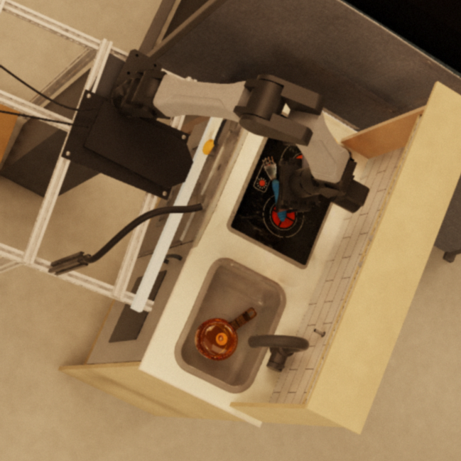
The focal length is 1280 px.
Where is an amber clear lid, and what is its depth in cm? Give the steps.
Position in the image: (220, 349)
Opposite edges: (218, 318), (218, 360)
Size in the image = 360 − 318 = 42 px
Real size ≈ 8.6 cm
Distance from the camera = focal length × real size / size in the image = 1280 × 8.6 / 42 = 262.1 cm
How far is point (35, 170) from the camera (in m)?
2.92
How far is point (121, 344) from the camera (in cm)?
270.2
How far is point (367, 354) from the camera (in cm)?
219.3
